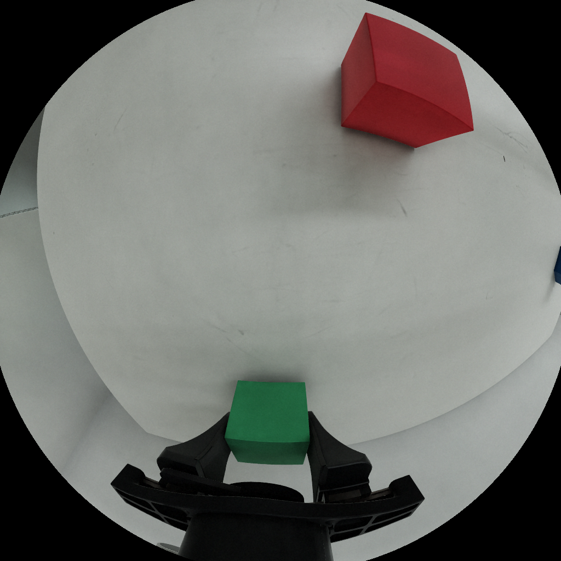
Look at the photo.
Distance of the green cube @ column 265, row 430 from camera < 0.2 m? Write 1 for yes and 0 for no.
1
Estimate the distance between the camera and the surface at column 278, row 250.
about 0.112 m
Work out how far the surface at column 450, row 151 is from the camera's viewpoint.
about 0.083 m
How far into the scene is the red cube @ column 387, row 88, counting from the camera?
about 0.041 m
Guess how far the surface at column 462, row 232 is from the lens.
about 0.102 m
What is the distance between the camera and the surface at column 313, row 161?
about 0.094 m
